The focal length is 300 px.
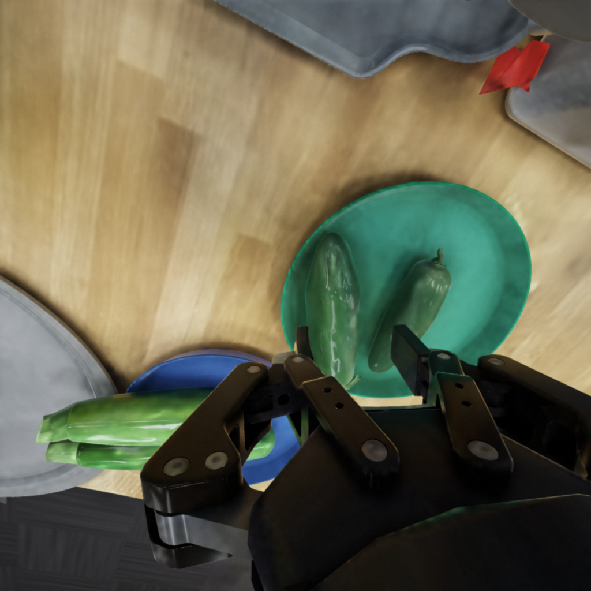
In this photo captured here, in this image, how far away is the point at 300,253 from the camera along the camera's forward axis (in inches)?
7.86

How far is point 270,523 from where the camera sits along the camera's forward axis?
0.062 meters

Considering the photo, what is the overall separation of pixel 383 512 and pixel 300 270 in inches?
6.90

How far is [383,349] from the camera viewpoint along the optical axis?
232 mm

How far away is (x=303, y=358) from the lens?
0.123 metres

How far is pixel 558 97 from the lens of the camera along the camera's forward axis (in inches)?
5.65

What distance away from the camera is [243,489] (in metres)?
0.075

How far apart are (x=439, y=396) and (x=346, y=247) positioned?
11.7 cm

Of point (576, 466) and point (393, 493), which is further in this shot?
point (576, 466)

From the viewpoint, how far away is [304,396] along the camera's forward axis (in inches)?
3.90

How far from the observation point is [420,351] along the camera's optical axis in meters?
0.134

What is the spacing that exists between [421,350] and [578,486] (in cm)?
7.0

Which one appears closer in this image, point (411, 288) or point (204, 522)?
point (204, 522)

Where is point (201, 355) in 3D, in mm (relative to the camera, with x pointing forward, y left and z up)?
(239, 76, -48)

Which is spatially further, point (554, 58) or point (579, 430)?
point (554, 58)

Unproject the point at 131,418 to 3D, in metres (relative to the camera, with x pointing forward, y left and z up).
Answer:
(0.228, 0.126, -0.095)

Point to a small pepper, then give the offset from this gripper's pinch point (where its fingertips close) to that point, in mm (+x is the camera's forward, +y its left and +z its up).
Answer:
(411, 306), offset (39, -52, 18)

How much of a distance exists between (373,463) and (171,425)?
0.693ft
